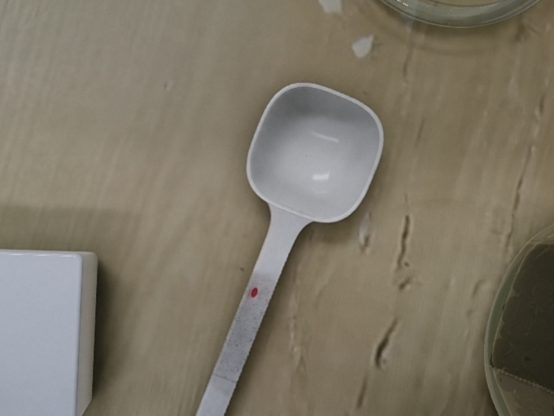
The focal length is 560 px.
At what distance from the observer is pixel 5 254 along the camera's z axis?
6.68 inches

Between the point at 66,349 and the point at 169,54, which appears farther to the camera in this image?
the point at 169,54

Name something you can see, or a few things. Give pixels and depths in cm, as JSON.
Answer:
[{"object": "white spoon", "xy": [326, 146], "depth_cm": 21.5}]

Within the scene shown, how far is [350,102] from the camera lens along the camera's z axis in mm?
196

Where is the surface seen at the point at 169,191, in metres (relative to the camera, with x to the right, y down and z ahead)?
(-0.040, -0.006, 0.208)

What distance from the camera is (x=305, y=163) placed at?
215 millimetres

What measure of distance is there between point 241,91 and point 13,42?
87mm

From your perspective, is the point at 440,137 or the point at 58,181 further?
the point at 440,137

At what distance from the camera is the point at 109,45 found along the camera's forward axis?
208mm

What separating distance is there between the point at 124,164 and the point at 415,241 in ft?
0.37

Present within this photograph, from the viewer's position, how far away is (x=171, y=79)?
8.30 inches

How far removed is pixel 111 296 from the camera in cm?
20.2

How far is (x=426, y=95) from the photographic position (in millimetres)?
225

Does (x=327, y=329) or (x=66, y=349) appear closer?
(x=66, y=349)

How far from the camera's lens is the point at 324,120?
21.1cm

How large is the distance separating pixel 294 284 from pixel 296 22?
0.10 m

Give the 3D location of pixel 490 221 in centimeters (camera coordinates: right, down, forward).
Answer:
(8.2, 0.5, 22.6)

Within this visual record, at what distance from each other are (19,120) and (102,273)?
0.07 m
